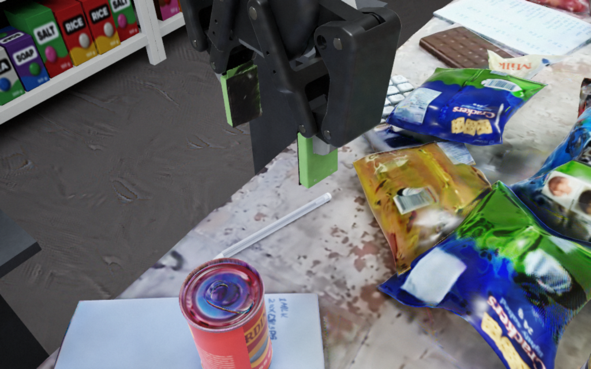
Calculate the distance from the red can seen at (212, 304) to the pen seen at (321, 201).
202 mm
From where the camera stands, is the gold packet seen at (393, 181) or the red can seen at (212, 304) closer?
The red can
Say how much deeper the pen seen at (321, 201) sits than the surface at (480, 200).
63 mm
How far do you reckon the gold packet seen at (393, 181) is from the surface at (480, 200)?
79 mm
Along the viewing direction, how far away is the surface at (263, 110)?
869 mm
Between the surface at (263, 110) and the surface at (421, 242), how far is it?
520 mm
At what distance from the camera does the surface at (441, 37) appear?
702 mm
